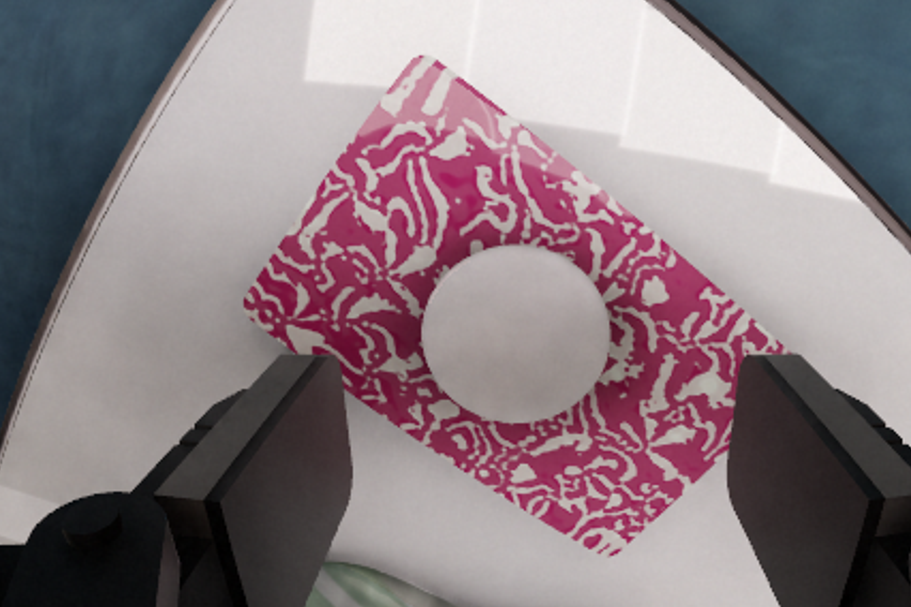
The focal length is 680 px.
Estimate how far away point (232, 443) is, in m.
0.06
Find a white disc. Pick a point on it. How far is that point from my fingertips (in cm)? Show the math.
Where the fingertips would meet: pixel (540, 436), depth: about 8.6 cm
White disc: pixel (510, 338), depth: about 10.2 cm
Ahead = object depth - fingertip depth = 10.2 - 8.6 = 1.6 cm
Right of the fingertips: about -0.4 cm
Down from the fingertips: about -1.2 cm
Distance = sqrt(ahead^2 + right^2 + down^2) = sqrt(1.6^2 + (-0.4)^2 + (-1.2)^2) = 2.0 cm
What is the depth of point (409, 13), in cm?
10.2
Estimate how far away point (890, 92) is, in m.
0.11
